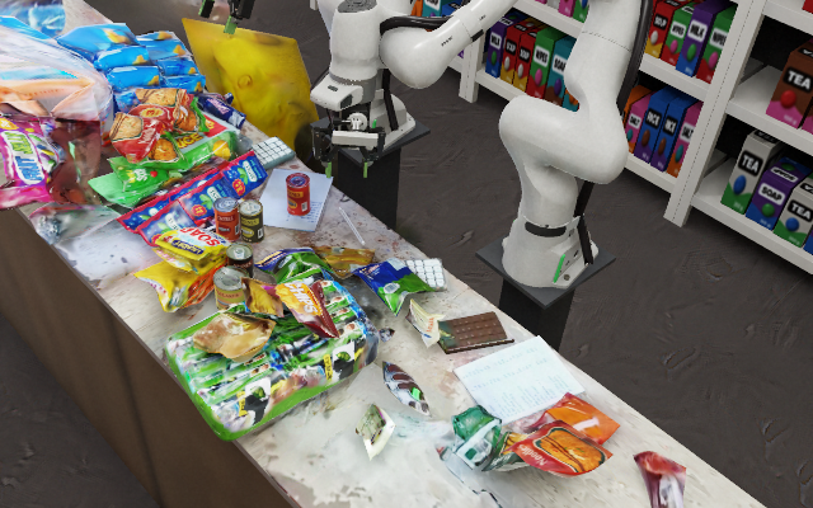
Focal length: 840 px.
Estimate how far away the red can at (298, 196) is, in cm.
192.8
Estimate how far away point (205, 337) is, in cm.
148.1
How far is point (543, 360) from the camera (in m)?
1.661
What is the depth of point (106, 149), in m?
1.998
